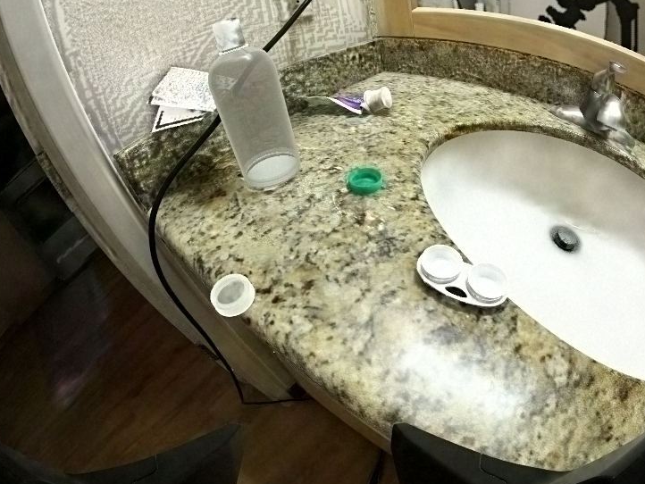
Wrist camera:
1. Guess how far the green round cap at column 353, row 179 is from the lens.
261 mm
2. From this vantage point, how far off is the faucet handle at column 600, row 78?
227 mm
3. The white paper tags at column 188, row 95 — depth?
262 mm
